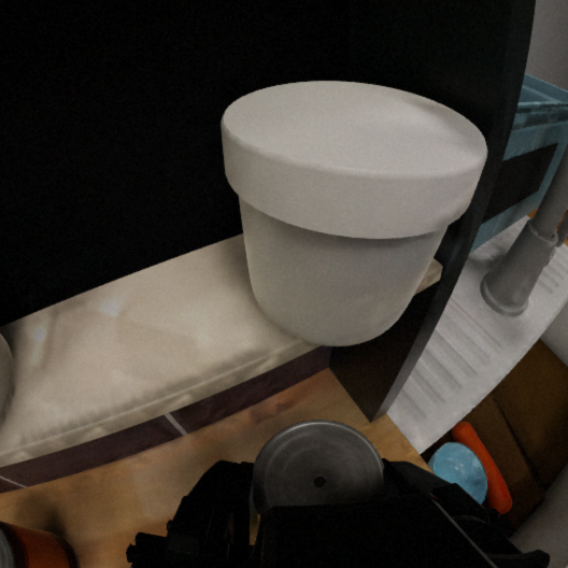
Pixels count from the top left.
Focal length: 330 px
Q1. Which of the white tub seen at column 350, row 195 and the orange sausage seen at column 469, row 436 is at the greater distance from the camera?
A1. The orange sausage

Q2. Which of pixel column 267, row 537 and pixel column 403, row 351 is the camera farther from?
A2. Pixel column 403, row 351

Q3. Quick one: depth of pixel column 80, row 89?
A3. Approximately 6.0 centimeters

